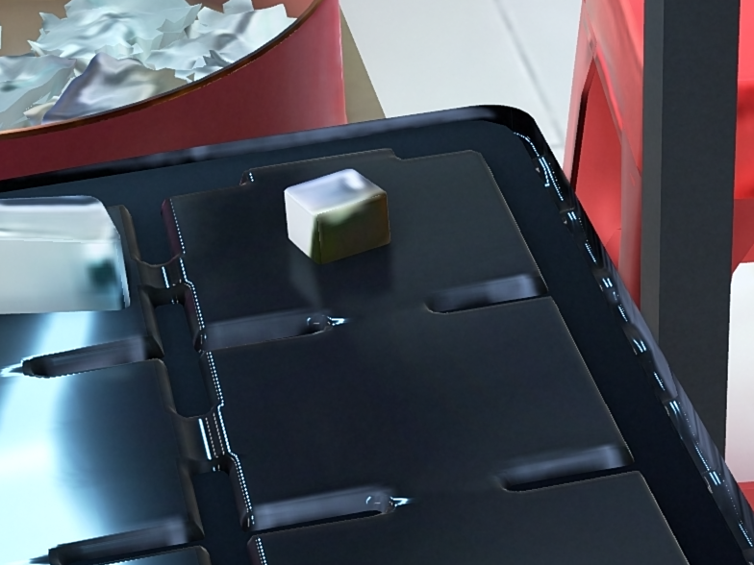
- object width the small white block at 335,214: 2.9 cm.
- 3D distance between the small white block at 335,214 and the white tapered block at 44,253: 7.7 cm.
